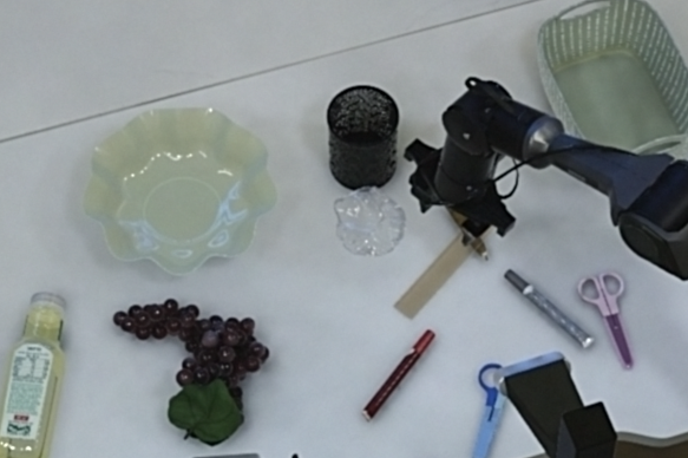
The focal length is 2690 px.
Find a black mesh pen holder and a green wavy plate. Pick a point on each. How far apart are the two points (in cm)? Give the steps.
Black mesh pen holder: pixel (360, 168), depth ~ 308.7 cm
Green wavy plate: pixel (220, 185), depth ~ 312.6 cm
Gap in the image plane ~ 16.6 cm
Depth gap = 312.6 - 308.7 = 3.9 cm
Total distance = sqrt(gap in the image plane**2 + depth gap**2) = sqrt(16.6**2 + 3.9**2) = 17.1 cm
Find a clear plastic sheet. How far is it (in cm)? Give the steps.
Location: (366, 217)
Edges: (367, 186), (374, 255)
Apparent size = sqrt((374 - 367)**2 + (255 - 186)**2) = 69 px
Real size ~ 8.4 cm
Distance = focal length * real size / apparent size = 2690 * 8.4 / 69 = 327.5 cm
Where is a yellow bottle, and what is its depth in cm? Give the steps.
Location: (43, 375)
Edges: (3, 381), (61, 391)
Apparent size = sqrt((61 - 3)**2 + (391 - 381)**2) = 59 px
Real size ~ 6.6 cm
Distance = focal length * real size / apparent size = 2690 * 6.6 / 59 = 300.9 cm
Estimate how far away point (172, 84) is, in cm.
320.1
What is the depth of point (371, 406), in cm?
298.0
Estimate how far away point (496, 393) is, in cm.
299.9
